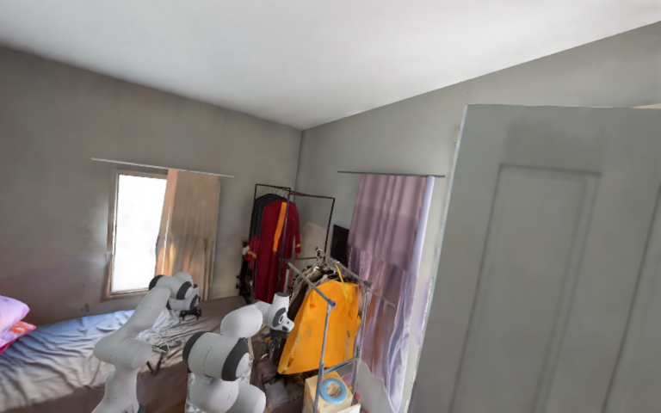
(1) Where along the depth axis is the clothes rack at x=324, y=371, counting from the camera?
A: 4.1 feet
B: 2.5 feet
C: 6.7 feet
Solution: A
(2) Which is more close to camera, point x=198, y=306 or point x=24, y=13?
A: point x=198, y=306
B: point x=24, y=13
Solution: B
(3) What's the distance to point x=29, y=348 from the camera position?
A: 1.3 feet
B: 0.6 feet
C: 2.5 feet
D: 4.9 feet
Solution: D
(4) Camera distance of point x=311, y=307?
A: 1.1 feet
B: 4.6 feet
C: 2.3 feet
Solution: B
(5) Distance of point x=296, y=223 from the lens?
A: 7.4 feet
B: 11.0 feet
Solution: A
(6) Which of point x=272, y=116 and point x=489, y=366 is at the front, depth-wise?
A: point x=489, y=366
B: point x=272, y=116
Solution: A
